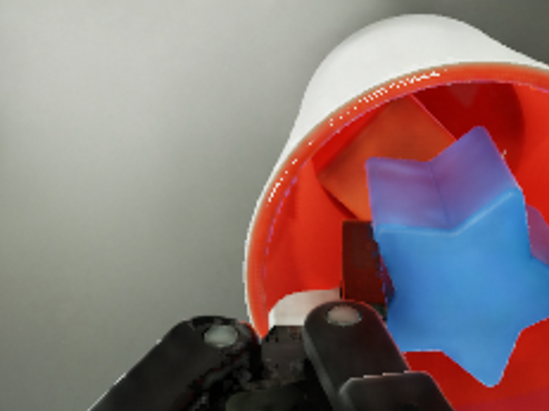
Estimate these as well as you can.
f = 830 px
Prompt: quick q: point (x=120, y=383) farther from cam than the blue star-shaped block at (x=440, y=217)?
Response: No

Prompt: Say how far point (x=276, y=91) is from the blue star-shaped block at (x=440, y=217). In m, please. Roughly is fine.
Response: 0.12

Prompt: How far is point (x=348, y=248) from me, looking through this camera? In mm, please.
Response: 155

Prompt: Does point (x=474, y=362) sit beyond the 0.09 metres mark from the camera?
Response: Yes

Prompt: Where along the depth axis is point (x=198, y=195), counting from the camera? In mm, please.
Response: 284

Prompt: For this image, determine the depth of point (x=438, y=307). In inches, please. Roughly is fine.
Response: 6

